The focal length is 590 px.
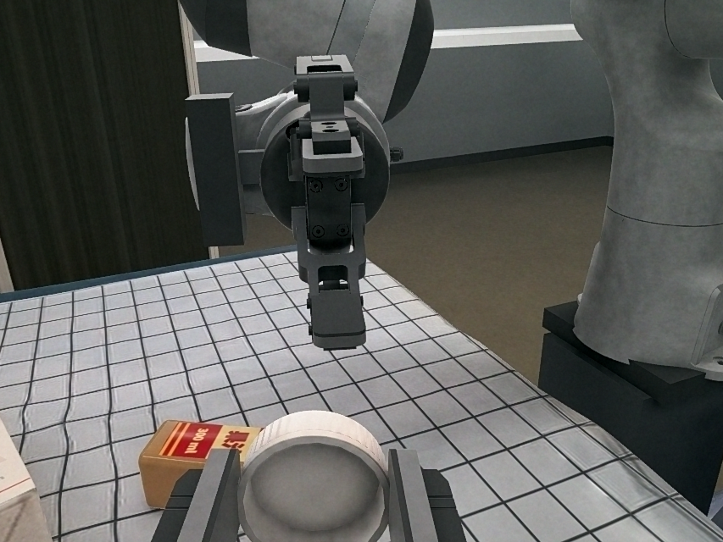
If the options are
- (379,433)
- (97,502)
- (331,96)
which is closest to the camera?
(331,96)

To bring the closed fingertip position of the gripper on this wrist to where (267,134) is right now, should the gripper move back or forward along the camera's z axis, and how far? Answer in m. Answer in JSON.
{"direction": "forward", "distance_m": 0.221}

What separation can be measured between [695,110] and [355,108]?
331mm

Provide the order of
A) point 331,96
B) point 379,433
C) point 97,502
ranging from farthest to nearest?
point 379,433 > point 97,502 > point 331,96

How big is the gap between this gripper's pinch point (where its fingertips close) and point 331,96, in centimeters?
16.0

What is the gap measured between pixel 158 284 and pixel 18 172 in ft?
1.363

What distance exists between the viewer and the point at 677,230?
1.785 ft

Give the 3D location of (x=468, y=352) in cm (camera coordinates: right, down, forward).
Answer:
(11.5, 8.8, 64.6)

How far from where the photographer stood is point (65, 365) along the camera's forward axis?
63.0 cm

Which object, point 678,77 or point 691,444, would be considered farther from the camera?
point 691,444

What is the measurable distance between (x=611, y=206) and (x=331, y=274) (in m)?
0.394

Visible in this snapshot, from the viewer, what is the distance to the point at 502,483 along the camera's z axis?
0.466 m

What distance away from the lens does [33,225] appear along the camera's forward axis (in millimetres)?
1058

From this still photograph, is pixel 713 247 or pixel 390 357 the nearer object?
pixel 713 247

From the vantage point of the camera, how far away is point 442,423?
53.5cm

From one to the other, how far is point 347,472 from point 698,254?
0.499 m

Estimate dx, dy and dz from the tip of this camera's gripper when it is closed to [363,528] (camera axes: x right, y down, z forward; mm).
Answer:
(13, 14, 11)

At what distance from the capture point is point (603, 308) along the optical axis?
1.990 ft

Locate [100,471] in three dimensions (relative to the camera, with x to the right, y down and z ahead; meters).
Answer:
(-0.214, 0.164, 0.479)

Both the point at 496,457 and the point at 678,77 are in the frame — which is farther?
the point at 678,77

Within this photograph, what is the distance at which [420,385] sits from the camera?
1.932 feet

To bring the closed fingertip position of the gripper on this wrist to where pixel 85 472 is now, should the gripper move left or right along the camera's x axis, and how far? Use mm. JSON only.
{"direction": "left", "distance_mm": 214}

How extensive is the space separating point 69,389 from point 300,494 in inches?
20.05

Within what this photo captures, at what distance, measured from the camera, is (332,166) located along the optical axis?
8.40 inches

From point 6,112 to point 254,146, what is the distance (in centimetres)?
82.5

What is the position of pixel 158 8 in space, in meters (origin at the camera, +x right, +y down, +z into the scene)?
(-0.418, -0.538, 1.203)

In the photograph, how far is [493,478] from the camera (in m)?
0.471
